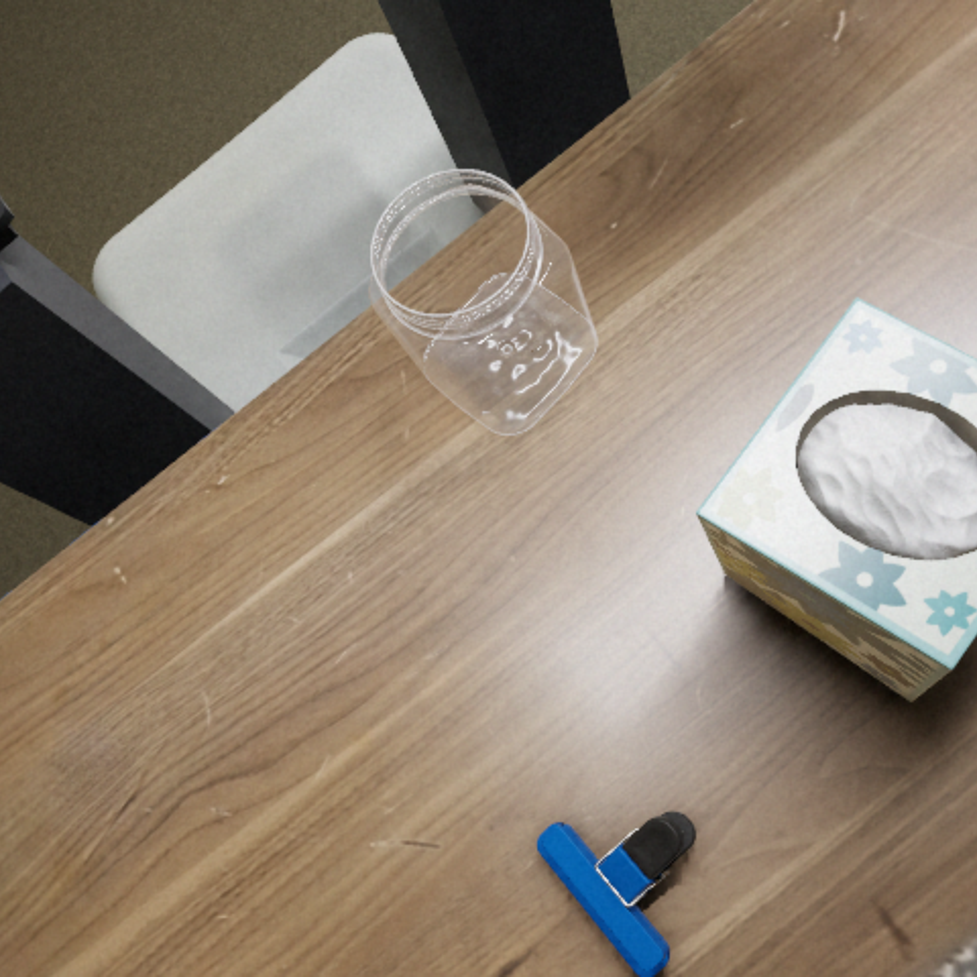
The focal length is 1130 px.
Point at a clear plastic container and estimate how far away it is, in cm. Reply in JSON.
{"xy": [454, 271], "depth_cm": 63.3}
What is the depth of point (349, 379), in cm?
66.9
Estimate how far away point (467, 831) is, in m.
0.569
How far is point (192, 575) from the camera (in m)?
0.659
